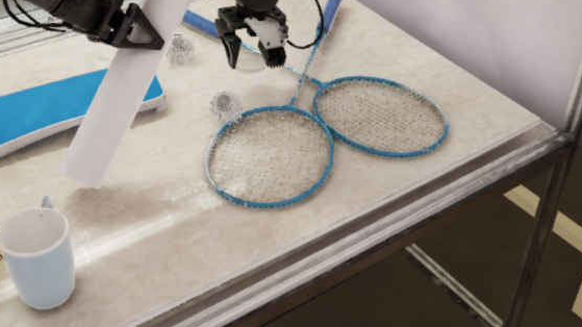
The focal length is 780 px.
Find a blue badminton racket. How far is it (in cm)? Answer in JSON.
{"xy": [446, 124], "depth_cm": 132.8}
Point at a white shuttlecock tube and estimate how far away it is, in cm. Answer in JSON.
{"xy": [162, 15], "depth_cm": 113.7}
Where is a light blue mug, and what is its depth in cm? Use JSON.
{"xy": [42, 243], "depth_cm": 100.3}
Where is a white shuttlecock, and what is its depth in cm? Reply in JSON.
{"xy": [177, 43], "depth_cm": 149.1}
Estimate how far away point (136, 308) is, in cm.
99.6
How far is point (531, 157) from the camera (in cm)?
131.8
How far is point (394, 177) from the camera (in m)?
1.226
